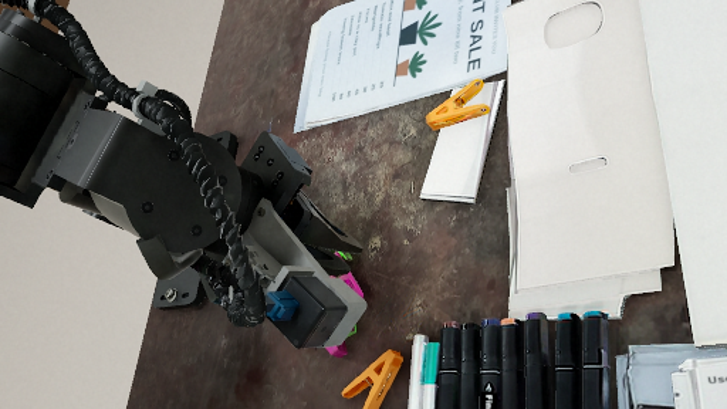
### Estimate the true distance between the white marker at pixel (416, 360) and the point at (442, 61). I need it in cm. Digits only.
27

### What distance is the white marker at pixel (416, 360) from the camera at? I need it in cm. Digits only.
51

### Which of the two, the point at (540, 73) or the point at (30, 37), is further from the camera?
point at (540, 73)

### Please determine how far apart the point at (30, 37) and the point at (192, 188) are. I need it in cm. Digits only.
12

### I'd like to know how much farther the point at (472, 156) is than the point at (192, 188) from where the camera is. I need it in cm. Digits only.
24

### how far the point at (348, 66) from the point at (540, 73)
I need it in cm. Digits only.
22

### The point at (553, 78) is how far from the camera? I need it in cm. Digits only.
53

